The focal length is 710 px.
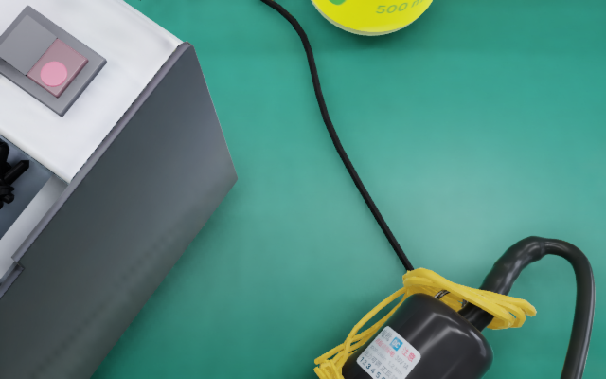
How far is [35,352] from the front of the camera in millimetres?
185

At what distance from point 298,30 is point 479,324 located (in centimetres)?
14.9

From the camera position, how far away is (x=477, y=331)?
0.243 meters

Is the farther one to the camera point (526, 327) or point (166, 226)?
point (526, 327)

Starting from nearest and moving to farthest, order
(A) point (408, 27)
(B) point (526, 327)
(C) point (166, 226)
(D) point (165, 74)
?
(D) point (165, 74)
(C) point (166, 226)
(B) point (526, 327)
(A) point (408, 27)

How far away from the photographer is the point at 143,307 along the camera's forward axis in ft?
0.934

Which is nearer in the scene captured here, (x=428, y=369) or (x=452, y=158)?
(x=428, y=369)

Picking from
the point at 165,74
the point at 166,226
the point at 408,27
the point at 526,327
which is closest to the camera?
the point at 165,74

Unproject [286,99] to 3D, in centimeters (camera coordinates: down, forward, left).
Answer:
(-3.9, 30.9, 0.7)

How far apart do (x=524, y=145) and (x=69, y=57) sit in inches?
8.71

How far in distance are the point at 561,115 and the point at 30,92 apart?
0.243m

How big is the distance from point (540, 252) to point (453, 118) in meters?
0.075

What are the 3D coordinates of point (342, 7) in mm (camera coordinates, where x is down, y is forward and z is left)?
(-74, 287, -16)

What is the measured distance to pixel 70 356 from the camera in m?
0.221

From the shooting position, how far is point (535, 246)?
264mm

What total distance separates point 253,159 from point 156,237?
0.086m

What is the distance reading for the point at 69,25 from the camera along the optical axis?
5.76 inches

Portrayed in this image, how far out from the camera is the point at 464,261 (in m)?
0.297

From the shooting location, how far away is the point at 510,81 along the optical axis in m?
0.317

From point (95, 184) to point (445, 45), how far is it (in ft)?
0.697

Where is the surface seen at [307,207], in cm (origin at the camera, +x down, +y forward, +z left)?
(0.7, 29.8, -0.2)

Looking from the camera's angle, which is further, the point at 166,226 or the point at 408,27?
the point at 408,27

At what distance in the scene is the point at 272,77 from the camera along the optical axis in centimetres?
31.1
